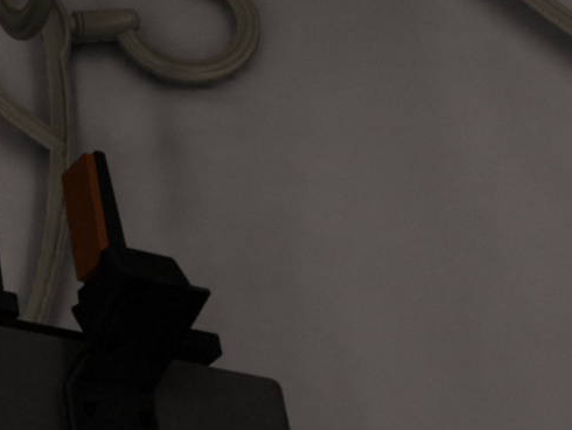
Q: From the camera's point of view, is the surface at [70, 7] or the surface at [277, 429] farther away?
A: Measured from the camera, the farther of the surface at [277, 429] and the surface at [70, 7] is the surface at [70, 7].
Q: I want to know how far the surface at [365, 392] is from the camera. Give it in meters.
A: In this image, the depth of the surface at [365, 392] is roughly 0.767 metres.
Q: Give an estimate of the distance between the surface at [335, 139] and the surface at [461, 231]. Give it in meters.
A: The Euclidean distance from the surface at [335, 139] to the surface at [461, 231] measures 0.065 metres.
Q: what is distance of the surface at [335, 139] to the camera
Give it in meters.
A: Looking through the camera, the surface at [335, 139] is about 0.829 metres away.
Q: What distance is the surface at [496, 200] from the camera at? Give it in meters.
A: The camera sees the surface at [496, 200] at a depth of 0.824 metres.
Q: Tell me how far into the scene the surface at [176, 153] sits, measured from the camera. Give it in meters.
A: In camera coordinates, the surface at [176, 153] has a depth of 0.814 metres.
